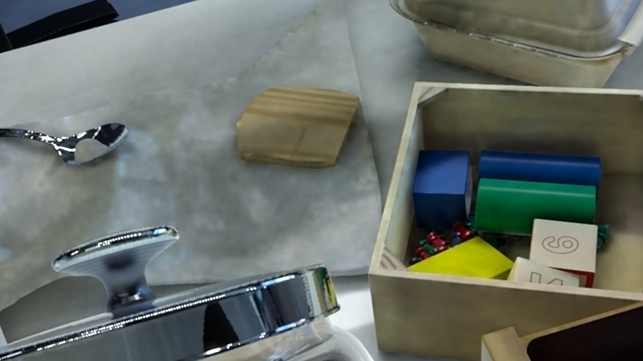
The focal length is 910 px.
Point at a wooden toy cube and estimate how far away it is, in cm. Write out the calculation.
Location: (564, 247)
Edge pixels: (530, 250), (595, 257)
Span in pixels = √((595 − 530)² + (257 − 250)²) = 65 px
True span ≈ 2.9 cm
Distance = focal length × true span / span in pixels = 910 × 2.9 / 65 = 40.6 cm
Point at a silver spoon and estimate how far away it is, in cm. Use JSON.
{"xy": [113, 139], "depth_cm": 57.4}
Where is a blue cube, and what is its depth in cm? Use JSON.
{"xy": [442, 182], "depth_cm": 47.4}
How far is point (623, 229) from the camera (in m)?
0.469
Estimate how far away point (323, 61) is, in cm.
59.7
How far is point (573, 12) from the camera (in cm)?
50.2
